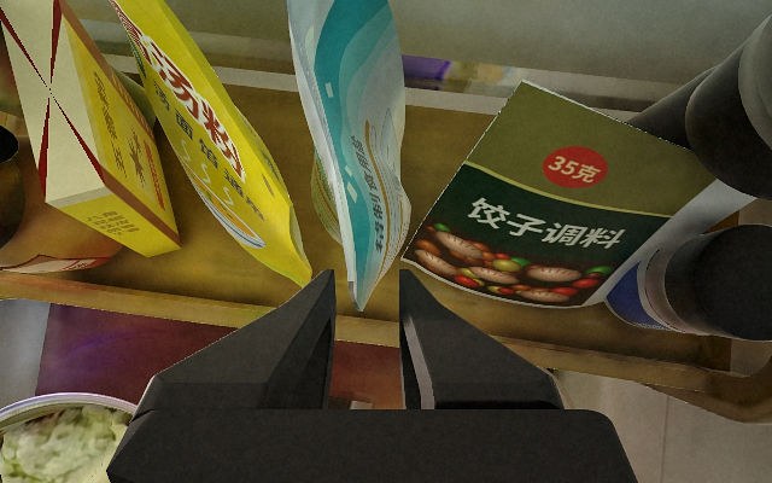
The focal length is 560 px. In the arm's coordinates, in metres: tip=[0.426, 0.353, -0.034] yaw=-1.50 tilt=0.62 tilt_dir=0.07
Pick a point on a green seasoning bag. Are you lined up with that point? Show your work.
Green seasoning bag: pixel (502, 238)
Spot straight below the gripper: (371, 283)
Gap right in the picture ≈ 0.055 m
Gap up in the picture ≈ 0.019 m
Picture right, in the arm's axes = (cos(yaw), sin(yaw)) = (cos(-1.50), sin(-1.50)) = (0.071, -0.997)
Picture up, in the arm's axes = (-sin(yaw), cos(yaw)) = (0.997, 0.071)
Move = gap right · picture right + gap up · picture up = 0.055 · (0.071, -0.997) + 0.019 · (0.997, 0.071) = (0.023, -0.053) m
Target = tip + move = (0.426, 0.353) + (0.023, -0.053) = (0.449, 0.300) m
Distance to move = √(0.023² + (-0.053)²) = 0.058 m
Lined up (within 0.02 m)? 0.058 ≥ 0.02, so no
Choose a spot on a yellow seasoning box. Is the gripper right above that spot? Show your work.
Yellow seasoning box: pixel (75, 144)
Spot straight below the gripper: (371, 283)
Gap right in the picture ≈ -0.091 m
Gap up in the picture ≈ 0.044 m
Picture right, in the arm's axes = (cos(yaw), sin(yaw)) = (cos(-1.50), sin(-1.50)) = (0.071, -0.997)
Picture up, in the arm's axes = (-sin(yaw), cos(yaw)) = (0.997, 0.071)
Move = gap right · picture right + gap up · picture up = -0.091 · (0.071, -0.997) + 0.044 · (0.997, 0.071) = (0.037, 0.094) m
Target = tip + move = (0.426, 0.353) + (0.037, 0.094) = (0.463, 0.447) m
Distance to move = √(0.037² + 0.094²) = 0.101 m
Lined up (within 0.02 m)? 0.101 ≥ 0.02, so no
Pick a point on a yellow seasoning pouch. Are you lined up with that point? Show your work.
Yellow seasoning pouch: pixel (191, 115)
Spot straight below the gripper: (371, 283)
Gap right in the picture ≈ -0.060 m
Gap up in the picture ≈ 0.056 m
Picture right, in the arm's axes = (cos(yaw), sin(yaw)) = (cos(-1.50), sin(-1.50)) = (0.071, -0.997)
Picture up, in the arm's axes = (-sin(yaw), cos(yaw)) = (0.997, 0.071)
Move = gap right · picture right + gap up · picture up = -0.060 · (0.071, -0.997) + 0.056 · (0.997, 0.071) = (0.052, 0.064) m
Target = tip + move = (0.426, 0.353) + (0.052, 0.064) = (0.478, 0.417) m
Distance to move = √(0.052² + 0.064²) = 0.082 m
Lined up (within 0.02 m)? 0.082 ≥ 0.02, so no
